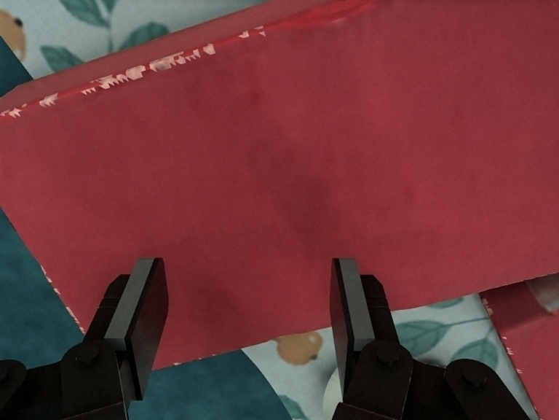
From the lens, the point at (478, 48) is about 14.9 cm away.
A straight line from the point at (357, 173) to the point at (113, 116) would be 7.7 cm long.
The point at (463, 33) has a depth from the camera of 14.7 cm.
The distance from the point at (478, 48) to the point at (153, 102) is 9.5 cm.
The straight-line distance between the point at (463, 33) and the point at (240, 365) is 20.4 cm.
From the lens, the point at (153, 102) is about 15.7 cm away.
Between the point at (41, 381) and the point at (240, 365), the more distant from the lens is the point at (240, 365).
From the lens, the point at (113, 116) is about 15.9 cm away.
